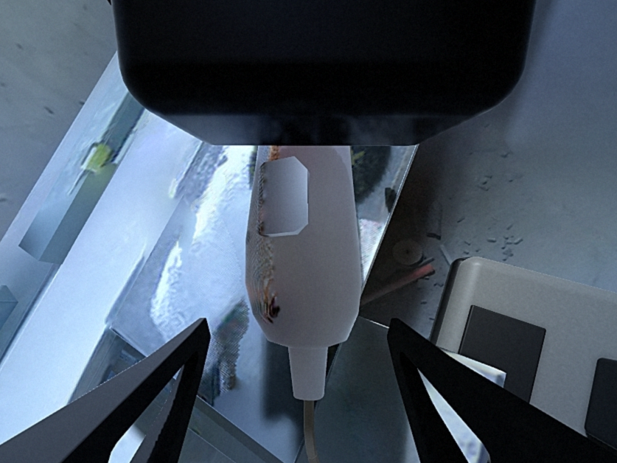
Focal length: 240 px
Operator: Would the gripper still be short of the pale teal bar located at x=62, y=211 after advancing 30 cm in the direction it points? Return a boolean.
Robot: false
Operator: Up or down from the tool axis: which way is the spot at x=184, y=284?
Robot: down
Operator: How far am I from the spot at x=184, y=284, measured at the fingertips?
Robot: 13.7 cm
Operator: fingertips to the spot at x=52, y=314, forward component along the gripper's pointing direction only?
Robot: 10.5 cm
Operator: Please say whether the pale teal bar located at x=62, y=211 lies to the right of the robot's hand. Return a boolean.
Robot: false
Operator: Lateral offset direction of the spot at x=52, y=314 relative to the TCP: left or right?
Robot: left
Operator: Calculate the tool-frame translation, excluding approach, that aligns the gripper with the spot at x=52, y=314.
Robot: left: 26.2 cm / down: 9.5 cm
